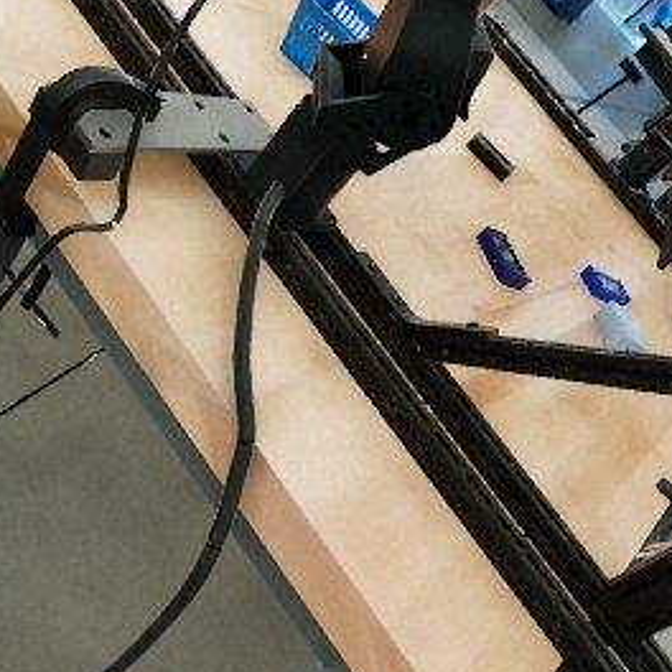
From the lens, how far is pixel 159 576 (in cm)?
134.2

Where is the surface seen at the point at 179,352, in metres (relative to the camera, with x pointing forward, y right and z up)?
(0.452, -0.087, -0.011)

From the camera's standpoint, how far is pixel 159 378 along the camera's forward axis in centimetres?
46.4

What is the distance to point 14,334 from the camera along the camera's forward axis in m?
1.490

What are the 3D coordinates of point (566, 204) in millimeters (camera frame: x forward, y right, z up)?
(1112, 300, 164)

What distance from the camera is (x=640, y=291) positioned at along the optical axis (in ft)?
3.558

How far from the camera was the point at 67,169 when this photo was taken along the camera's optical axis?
1.582ft

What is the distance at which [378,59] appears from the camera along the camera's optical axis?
1.675 ft

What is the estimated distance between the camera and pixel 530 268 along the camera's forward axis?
0.876m

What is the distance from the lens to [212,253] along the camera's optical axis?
522mm

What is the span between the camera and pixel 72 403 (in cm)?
147.1
